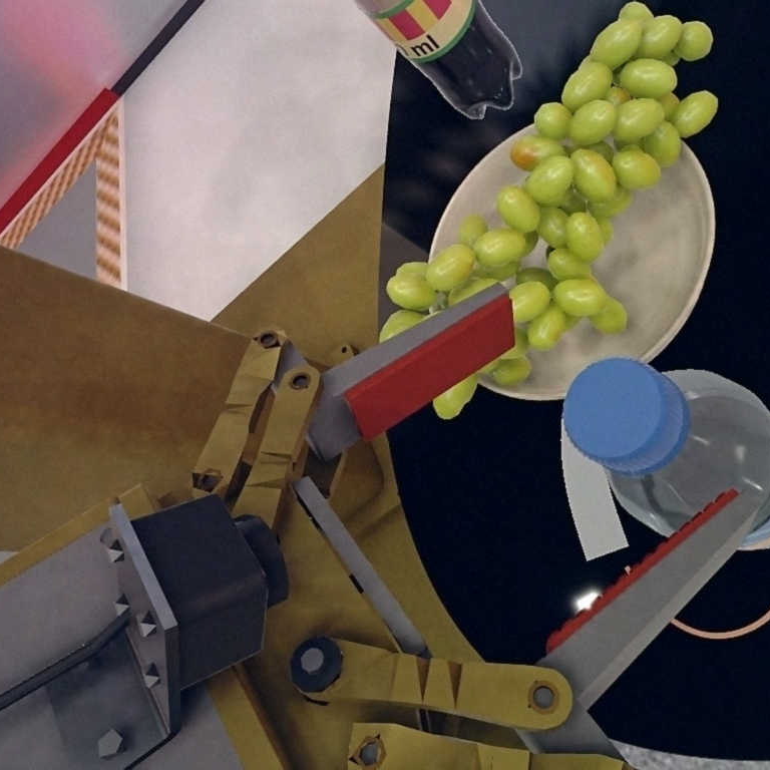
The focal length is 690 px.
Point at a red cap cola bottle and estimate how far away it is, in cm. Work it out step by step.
Position in the image: (470, 59)
Edge pixels: (416, 68), (483, 5)
Apparent size = √((483 - 416)² + (68 - 5)²) = 92 px
True size ≈ 6.0 cm
Depth = focal length × true size / apparent size = 690 × 6.0 / 92 = 45.0 cm
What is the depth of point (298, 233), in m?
1.212
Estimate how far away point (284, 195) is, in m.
1.256
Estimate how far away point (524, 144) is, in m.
0.378
